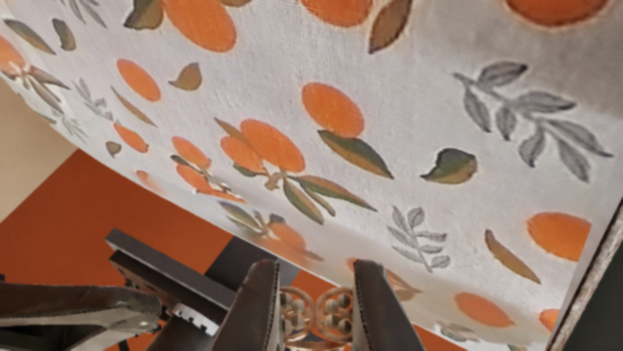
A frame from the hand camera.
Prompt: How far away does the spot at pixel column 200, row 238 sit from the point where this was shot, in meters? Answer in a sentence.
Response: The spot at pixel column 200, row 238 appears at a camera distance of 0.801 m.

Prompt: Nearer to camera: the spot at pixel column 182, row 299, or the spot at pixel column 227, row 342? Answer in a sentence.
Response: Checking the spot at pixel column 182, row 299 against the spot at pixel column 227, row 342, the one with less depth is the spot at pixel column 227, row 342.

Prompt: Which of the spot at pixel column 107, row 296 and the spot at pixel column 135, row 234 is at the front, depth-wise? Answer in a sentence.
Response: In this photo, of the spot at pixel column 107, row 296 and the spot at pixel column 135, row 234, the one closer to the camera is the spot at pixel column 107, row 296.

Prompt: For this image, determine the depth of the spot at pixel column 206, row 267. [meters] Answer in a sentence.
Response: The distance between the lens and the spot at pixel column 206, row 267 is 0.767 m.

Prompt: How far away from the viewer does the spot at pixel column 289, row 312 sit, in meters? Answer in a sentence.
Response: The distance between the lens and the spot at pixel column 289, row 312 is 0.103 m.

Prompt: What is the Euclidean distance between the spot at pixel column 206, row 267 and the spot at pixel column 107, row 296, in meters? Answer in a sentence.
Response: Measured point to point, the spot at pixel column 206, row 267 and the spot at pixel column 107, row 296 are 0.659 m apart.

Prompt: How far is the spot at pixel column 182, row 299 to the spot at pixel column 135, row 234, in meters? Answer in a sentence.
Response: The real-world distance between the spot at pixel column 182, row 299 and the spot at pixel column 135, row 234 is approximately 0.465 m.

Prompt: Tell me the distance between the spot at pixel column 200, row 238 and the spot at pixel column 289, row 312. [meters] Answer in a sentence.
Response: The Euclidean distance from the spot at pixel column 200, row 238 to the spot at pixel column 289, row 312 measures 0.719 m.

